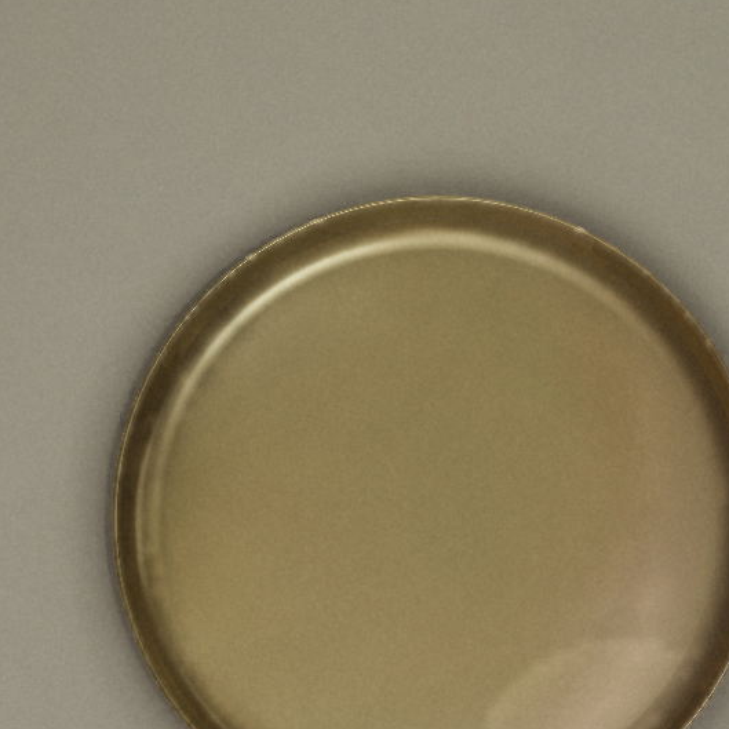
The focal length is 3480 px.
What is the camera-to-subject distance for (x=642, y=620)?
356 millimetres

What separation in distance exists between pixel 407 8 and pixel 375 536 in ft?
0.185

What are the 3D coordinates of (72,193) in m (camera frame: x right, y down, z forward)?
(-0.031, -0.018, 0.366)

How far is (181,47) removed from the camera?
369 millimetres

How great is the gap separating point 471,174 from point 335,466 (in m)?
0.034

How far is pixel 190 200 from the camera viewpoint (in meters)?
0.366

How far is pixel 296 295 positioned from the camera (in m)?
0.363

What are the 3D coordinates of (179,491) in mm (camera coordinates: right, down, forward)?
(-19, 13, 359)

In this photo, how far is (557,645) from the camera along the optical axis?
1.167ft

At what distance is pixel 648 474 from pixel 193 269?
0.171 ft

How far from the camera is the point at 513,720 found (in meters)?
0.355

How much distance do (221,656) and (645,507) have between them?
4.6 cm

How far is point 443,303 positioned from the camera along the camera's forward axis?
36.3 cm

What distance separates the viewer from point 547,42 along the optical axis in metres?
0.368
